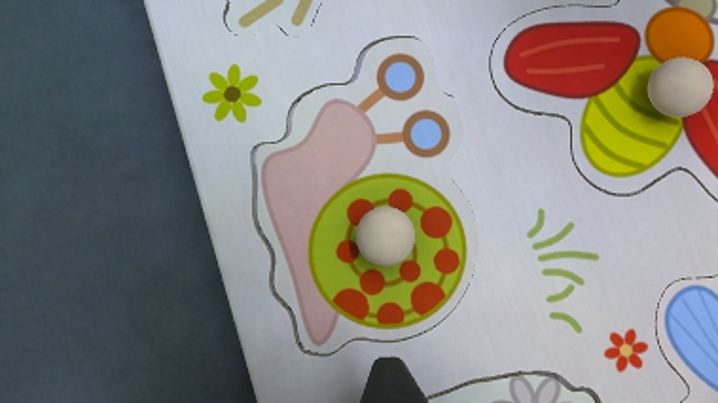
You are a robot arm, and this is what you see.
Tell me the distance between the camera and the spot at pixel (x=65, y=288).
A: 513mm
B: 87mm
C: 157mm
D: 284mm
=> C
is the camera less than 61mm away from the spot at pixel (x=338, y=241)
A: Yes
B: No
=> B
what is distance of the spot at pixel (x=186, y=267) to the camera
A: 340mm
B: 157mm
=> B
